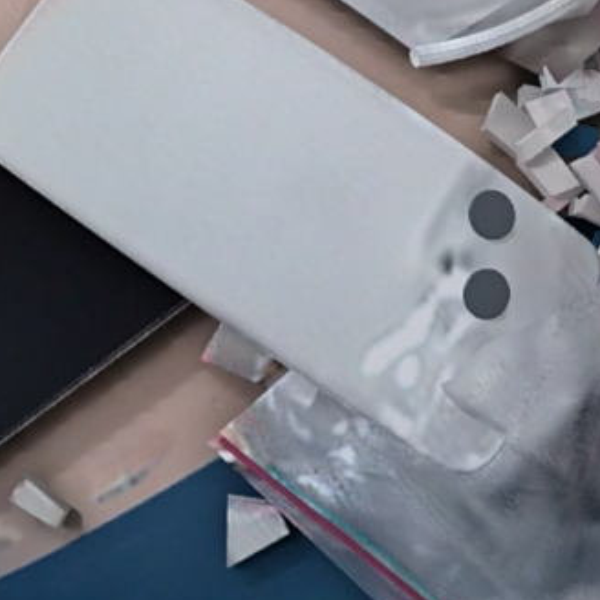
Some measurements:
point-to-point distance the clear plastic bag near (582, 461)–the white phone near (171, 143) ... 4.7 inches
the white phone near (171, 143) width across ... 2.4 inches
